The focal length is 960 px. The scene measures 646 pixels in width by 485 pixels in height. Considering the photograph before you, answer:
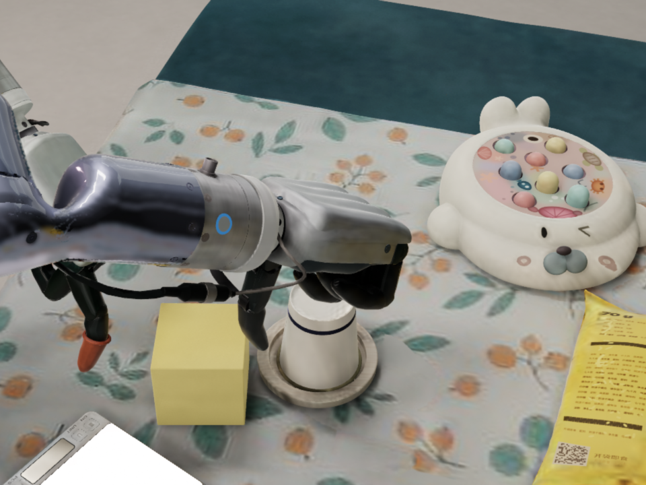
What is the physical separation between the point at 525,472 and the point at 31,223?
18.57 inches

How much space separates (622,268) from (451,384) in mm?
228

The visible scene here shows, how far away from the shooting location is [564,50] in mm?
1242

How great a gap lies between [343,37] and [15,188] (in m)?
0.863

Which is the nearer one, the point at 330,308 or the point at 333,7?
the point at 330,308

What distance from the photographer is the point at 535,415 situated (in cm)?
79.2

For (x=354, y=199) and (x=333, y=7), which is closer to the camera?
(x=354, y=199)

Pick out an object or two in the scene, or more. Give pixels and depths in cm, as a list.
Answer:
- white animal toy (538, 216): 90.9 cm
- yellow block (205, 353): 74.0 cm
- round coaster (364, 342): 83.2 cm

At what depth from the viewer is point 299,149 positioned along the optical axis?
105.5cm

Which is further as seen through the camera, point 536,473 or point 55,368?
point 55,368

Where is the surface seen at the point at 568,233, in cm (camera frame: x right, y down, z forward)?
(23.4, -0.9, 89.9)

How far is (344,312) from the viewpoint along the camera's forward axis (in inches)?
30.09

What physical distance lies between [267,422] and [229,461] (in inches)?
1.85

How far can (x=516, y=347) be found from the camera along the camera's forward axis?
33.36 inches

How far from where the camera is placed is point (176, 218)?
503 mm

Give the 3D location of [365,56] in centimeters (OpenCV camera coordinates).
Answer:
(5.4, -23.4, 120.7)

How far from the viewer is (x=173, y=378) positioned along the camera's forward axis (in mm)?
734

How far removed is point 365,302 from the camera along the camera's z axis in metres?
0.637
